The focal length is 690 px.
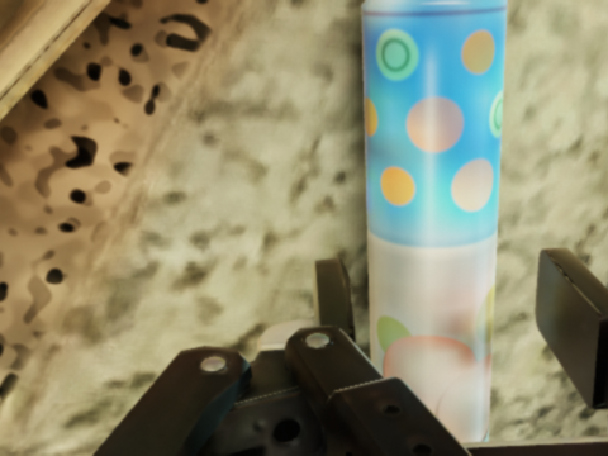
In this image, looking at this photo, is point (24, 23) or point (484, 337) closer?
point (24, 23)

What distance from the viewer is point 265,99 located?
162 millimetres

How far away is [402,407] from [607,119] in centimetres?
14.6

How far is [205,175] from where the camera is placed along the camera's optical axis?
16.3cm

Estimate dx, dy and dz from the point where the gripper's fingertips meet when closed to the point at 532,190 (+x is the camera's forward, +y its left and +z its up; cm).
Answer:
(3.0, -3.4, 2.5)

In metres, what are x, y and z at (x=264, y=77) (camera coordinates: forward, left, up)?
(0.160, 0.009, 0.035)

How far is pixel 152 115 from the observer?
154mm

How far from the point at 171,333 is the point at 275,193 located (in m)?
0.043

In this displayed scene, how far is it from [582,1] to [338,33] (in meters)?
0.074

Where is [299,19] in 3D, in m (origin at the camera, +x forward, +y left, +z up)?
(0.159, 0.001, 0.048)

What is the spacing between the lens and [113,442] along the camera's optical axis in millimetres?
98

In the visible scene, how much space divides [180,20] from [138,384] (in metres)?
0.088

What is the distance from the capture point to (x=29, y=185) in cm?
14.9

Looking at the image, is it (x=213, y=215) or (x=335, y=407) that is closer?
(x=335, y=407)

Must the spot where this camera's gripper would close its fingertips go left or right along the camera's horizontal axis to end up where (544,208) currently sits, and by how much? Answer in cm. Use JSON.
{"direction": "right", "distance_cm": 3.8}

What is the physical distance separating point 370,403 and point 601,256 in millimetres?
153

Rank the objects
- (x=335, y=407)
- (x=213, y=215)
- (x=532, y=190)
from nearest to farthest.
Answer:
(x=335, y=407), (x=213, y=215), (x=532, y=190)

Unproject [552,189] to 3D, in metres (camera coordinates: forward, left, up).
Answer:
(0.204, -0.075, 0.012)

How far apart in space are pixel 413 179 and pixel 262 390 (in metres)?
0.062

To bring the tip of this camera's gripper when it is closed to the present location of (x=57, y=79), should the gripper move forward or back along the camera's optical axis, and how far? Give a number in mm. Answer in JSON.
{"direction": "back", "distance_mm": 26}

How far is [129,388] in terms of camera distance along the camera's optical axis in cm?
17.2

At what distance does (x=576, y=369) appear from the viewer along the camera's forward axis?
0.470 feet

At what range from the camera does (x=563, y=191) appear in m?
0.206

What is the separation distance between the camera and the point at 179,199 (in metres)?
0.162

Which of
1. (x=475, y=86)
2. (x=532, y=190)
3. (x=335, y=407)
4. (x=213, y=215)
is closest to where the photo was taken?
(x=335, y=407)

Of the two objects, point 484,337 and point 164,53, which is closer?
point 164,53

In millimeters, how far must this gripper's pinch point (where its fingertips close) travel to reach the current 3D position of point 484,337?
18
